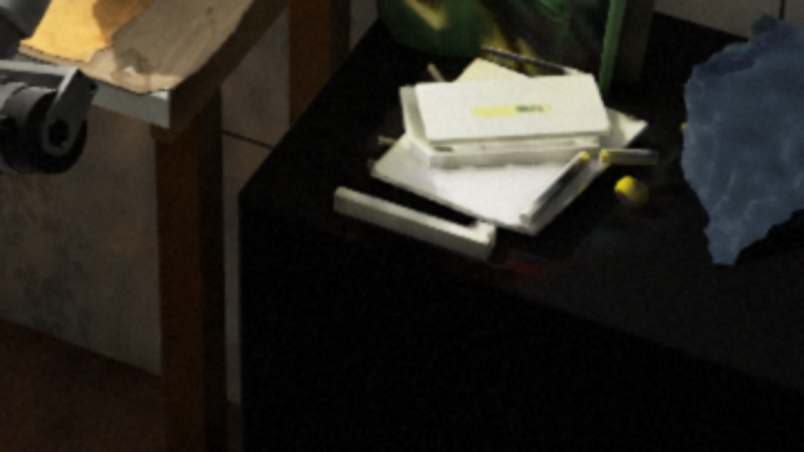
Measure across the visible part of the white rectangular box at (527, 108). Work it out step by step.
Physical size ≈ 15.4 cm
Opposite edges: (421, 115), (603, 104)
Apparent size = √((603 - 421)² + (115 - 104)²) = 182 px
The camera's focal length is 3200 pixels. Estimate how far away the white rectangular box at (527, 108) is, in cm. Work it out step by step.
Depth = focal length × physical size / apparent size = 3200 × 15.4 / 182 = 270.8 cm
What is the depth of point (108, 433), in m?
3.450
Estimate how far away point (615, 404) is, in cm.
260.7
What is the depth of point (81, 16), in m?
2.674
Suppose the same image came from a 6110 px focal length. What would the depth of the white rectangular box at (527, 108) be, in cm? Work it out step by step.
Depth = focal length × physical size / apparent size = 6110 × 15.4 / 182 = 517.0 cm
